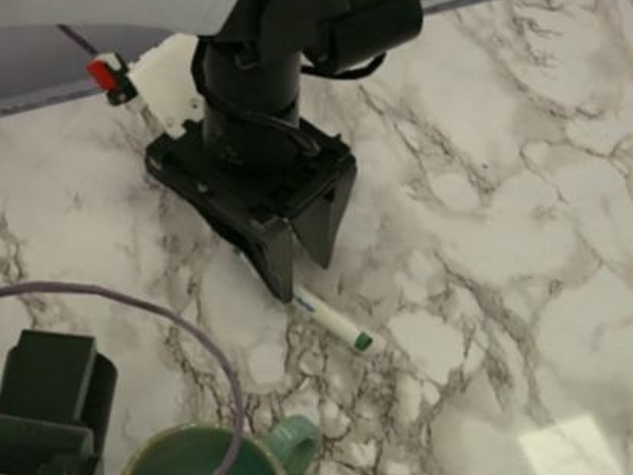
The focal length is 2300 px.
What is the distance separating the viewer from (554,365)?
1442 millimetres

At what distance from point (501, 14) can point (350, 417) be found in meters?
0.364

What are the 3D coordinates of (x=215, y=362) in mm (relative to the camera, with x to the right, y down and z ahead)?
(-63, 78, 1432)

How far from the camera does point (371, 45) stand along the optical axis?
4.375 ft

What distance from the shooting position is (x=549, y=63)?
1.603 metres

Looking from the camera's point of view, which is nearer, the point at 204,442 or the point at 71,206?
the point at 204,442

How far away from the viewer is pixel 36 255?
58.21 inches

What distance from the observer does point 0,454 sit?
1.024 metres

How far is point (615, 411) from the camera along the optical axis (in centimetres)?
142.2

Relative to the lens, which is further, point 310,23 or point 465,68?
point 465,68

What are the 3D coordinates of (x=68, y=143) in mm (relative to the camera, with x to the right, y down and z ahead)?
(-166, -63, 1539)

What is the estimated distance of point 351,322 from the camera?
1443 millimetres

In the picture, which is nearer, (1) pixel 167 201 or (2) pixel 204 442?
(2) pixel 204 442

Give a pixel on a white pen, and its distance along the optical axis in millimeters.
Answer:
[360, 340], 1435 millimeters

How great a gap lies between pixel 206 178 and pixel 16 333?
166mm

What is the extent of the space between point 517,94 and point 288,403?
12.00 inches

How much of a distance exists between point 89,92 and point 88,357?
0.498 m

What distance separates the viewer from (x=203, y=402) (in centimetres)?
141.3
